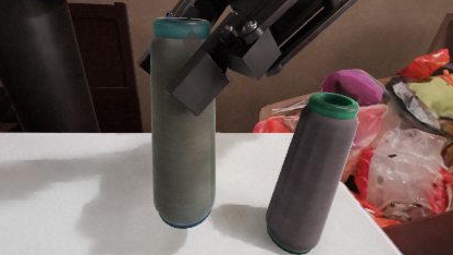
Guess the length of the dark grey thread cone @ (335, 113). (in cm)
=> 10.6 centimetres
